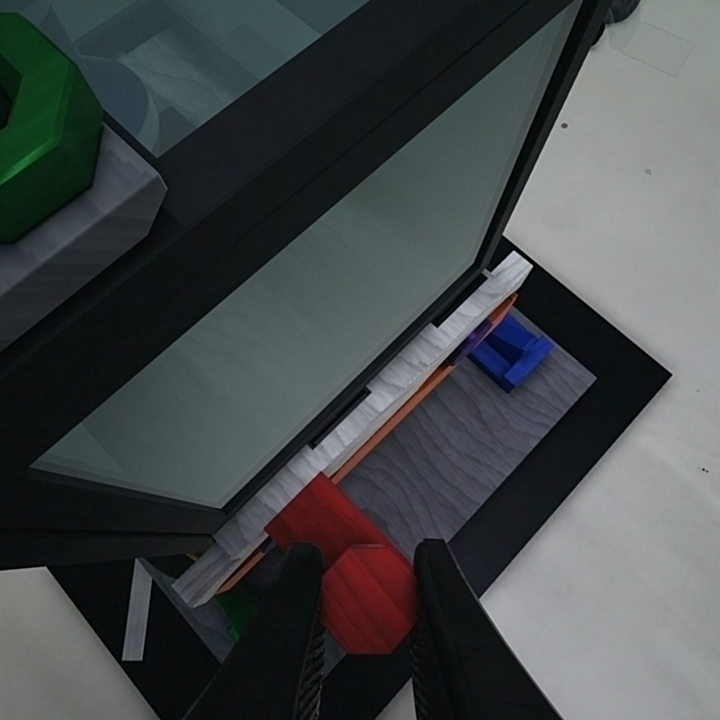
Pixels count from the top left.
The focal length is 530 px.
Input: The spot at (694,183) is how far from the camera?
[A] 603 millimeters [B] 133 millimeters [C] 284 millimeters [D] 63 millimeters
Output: C
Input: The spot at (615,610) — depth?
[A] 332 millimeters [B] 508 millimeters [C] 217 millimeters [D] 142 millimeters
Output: C
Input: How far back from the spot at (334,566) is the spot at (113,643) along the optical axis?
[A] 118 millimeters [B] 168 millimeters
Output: A
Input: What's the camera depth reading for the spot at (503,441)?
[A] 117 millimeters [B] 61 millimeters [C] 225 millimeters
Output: C
